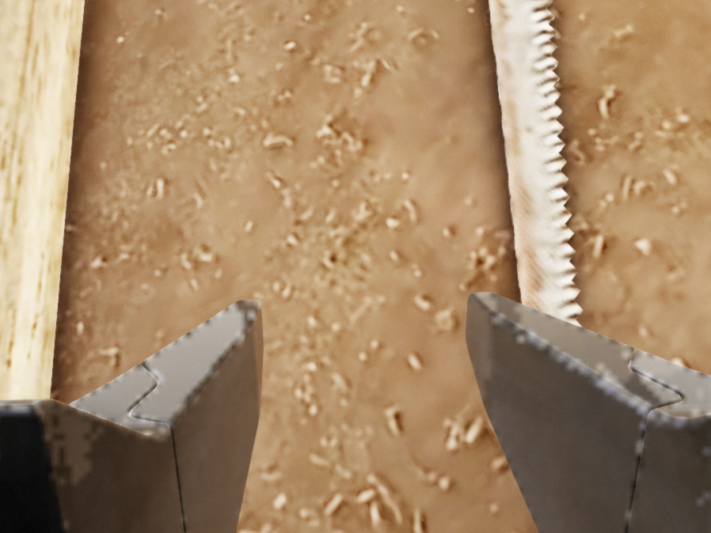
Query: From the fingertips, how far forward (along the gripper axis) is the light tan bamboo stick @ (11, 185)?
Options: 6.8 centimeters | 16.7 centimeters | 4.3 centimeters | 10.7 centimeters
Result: 6.8 centimeters
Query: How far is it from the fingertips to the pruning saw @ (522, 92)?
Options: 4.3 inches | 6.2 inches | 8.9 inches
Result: 4.3 inches
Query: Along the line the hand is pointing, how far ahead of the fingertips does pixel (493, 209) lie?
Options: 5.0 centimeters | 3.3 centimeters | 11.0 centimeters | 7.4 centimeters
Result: 7.4 centimeters
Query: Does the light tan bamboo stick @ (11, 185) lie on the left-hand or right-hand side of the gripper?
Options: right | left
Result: left
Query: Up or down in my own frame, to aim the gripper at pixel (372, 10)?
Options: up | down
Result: up
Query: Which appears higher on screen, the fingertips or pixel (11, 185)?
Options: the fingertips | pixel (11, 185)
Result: pixel (11, 185)
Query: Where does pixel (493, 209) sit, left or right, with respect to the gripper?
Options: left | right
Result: right
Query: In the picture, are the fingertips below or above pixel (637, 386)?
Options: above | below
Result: above
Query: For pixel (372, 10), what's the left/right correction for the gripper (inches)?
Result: right 0.5 inches
